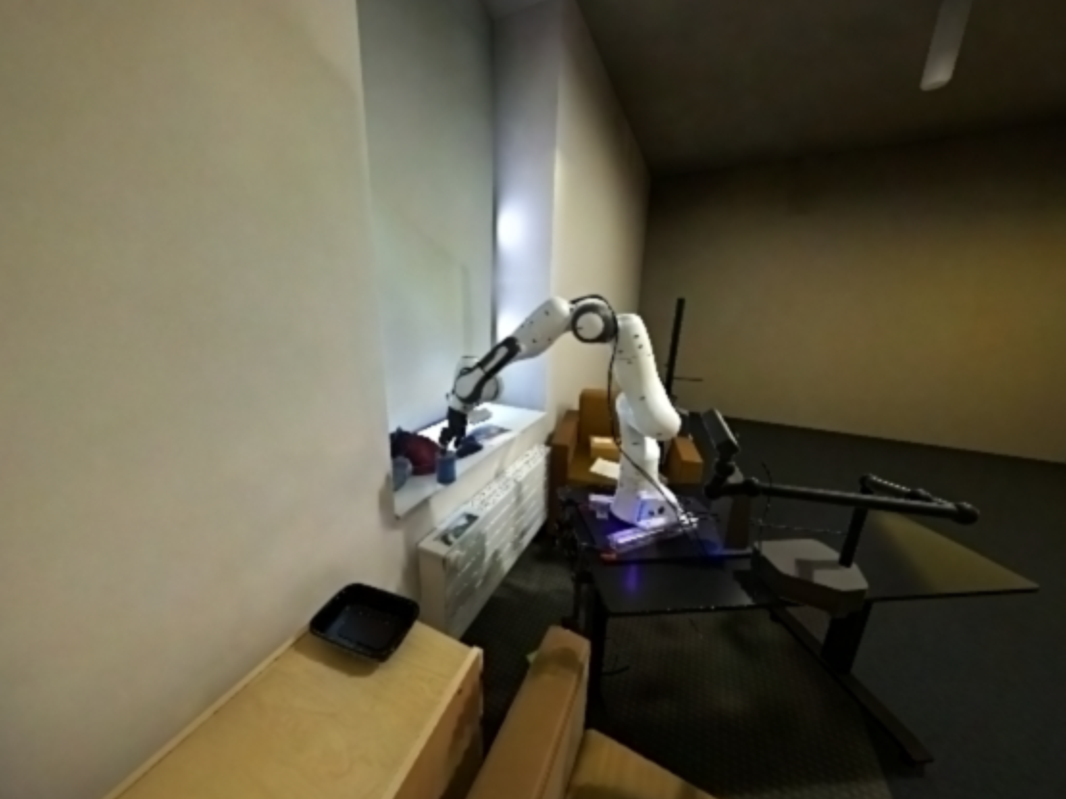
(1) Find the true width of the black container. In cm, please. Roughly is fine.
Solution: The real width of the black container is roughly 21cm.
(2) Is it the black container or the sofa seen at x=551, y=726 that's closer to the camera?
Solution: From the camera's viewpoint, the closer of the black container and the sofa seen at x=551, y=726 is the sofa.
(3) Please estimate how far the black container seen at x=358, y=632 lies from the sofa seen at x=551, y=726. In cm, please. Roughly is fine.
Solution: The distance separating the black container seen at x=358, y=632 and the sofa seen at x=551, y=726 is roughly 45cm.
